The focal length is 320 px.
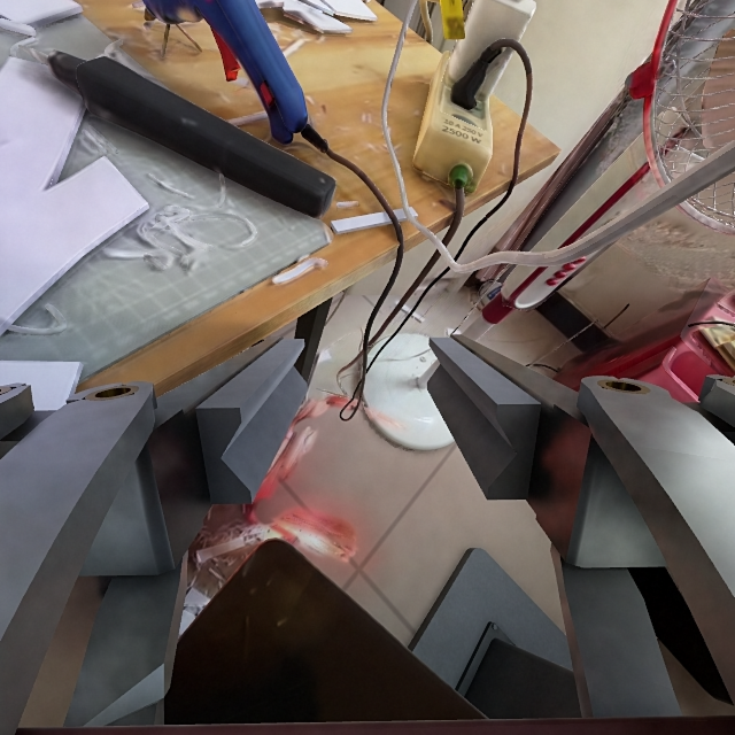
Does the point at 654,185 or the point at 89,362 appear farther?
the point at 654,185

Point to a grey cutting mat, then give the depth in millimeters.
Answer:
(136, 300), 142 millimeters

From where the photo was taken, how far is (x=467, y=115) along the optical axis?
0.843 ft

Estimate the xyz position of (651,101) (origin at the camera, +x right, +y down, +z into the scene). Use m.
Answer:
(0.240, -0.225, 0.274)

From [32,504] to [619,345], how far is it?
1.237 metres

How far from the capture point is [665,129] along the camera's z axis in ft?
1.188

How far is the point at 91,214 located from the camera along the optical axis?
14.9cm

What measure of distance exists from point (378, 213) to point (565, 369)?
1226mm

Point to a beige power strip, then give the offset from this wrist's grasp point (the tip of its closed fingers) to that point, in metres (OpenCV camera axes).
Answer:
(467, 129), offset (0.074, -0.173, 0.119)

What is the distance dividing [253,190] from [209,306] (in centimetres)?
8.7

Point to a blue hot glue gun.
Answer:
[242, 22]

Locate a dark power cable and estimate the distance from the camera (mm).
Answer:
[371, 318], 252 mm

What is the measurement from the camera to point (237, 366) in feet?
0.250

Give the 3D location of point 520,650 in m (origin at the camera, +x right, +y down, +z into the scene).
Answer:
(0.312, 0.576, 0.660)

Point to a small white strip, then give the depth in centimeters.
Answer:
(362, 225), 20.5 centimeters

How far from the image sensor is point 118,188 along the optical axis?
160 millimetres

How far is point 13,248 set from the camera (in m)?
0.132

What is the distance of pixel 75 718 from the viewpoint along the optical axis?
0.107ft

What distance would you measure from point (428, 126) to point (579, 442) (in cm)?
25.9

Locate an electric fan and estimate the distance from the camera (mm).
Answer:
(713,128), 287 mm

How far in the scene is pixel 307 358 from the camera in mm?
620

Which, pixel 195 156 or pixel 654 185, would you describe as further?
pixel 654 185

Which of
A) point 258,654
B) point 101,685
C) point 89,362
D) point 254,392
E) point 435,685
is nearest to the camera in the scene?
point 101,685
